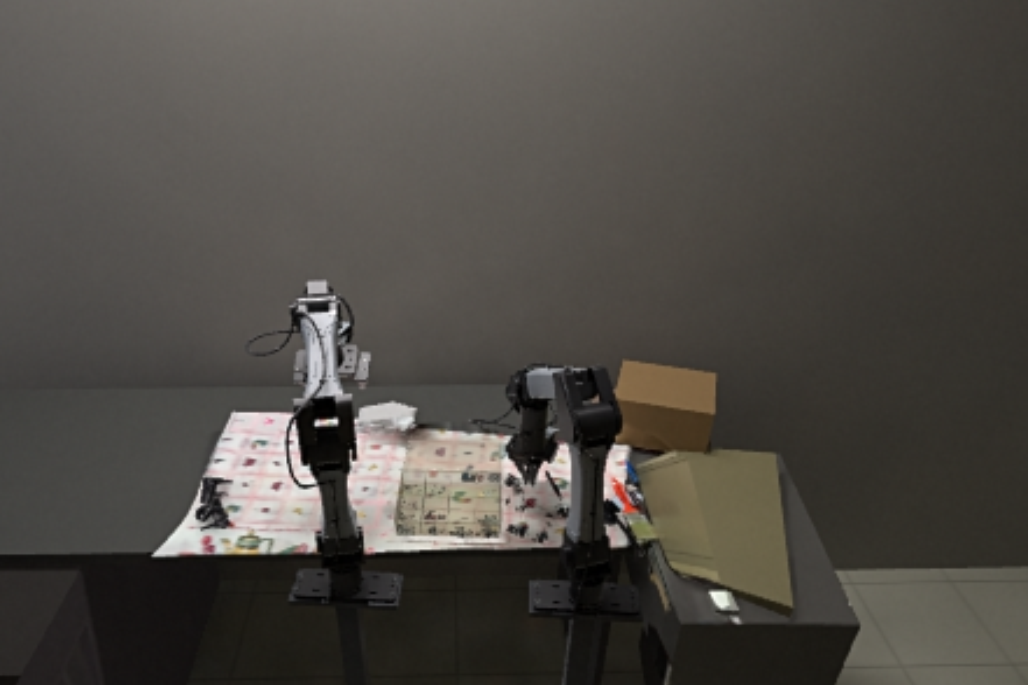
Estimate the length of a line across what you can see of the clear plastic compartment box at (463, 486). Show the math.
True size ≈ 22.6 cm
Edge pixels: (399, 486), (501, 486)
Size in the image = 501 − 399 = 102 px
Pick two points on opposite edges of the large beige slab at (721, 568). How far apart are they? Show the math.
True size ≈ 42.8 cm
Edge pixels: (627, 568), (833, 568)
Size in the image = 833 − 627 = 206 px
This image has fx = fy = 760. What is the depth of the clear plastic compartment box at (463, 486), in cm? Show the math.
Depth = focal length × true size ÷ size in the image = 760 × 22.6 ÷ 102 = 168.4 cm
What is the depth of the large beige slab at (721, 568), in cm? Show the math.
Depth = focal length × true size ÷ size in the image = 760 × 42.8 ÷ 206 = 157.9 cm
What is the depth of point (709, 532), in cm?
158.2
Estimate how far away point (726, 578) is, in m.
1.47
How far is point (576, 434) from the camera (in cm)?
125.2
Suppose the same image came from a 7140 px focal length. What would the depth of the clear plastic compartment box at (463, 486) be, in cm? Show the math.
Depth = focal length × true size ÷ size in the image = 7140 × 22.6 ÷ 102 = 1582.0 cm
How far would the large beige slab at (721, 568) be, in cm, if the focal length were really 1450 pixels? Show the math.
Depth = focal length × true size ÷ size in the image = 1450 × 42.8 ÷ 206 = 301.3 cm
